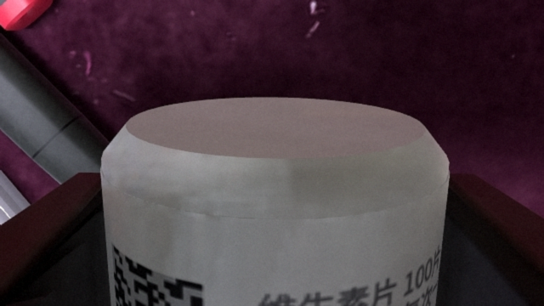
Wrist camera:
Need the closer of the surface at (418, 280) and the surface at (20, 129) to the camera.
Answer: surface at (418, 280)
What distance is the surface at (172, 228) from the camera at? Give it in cm.
Answer: 4.0
distance camera the surface at (289, 185)
Give it in cm.
Answer: 3.9
What's the distance to the surface at (152, 229) from the camera position? Give it in cm.
Answer: 4.2
i need the depth for the surface at (490, 263)
Give it in cm.
Answer: 4.2
What is the depth value of the surface at (99, 222)? Give it in cm.
Answer: 5.0
Any idea how far the surface at (152, 229) is from the surface at (418, 280)? Give it in cm.
Answer: 2.4
